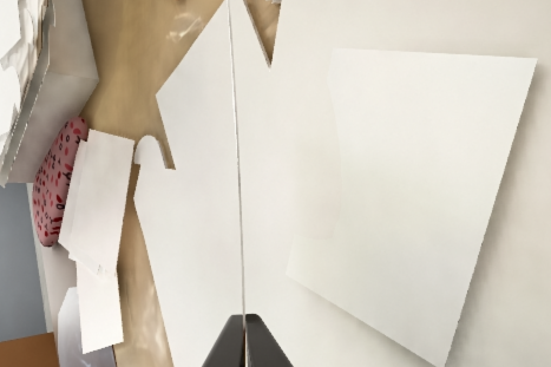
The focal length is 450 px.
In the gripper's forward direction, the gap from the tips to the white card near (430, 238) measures 6.7 cm.
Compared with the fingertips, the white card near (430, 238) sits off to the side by 7.7 cm right.
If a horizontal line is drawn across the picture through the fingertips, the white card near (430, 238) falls above it.
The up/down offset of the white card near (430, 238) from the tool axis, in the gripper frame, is 1.3 cm down.
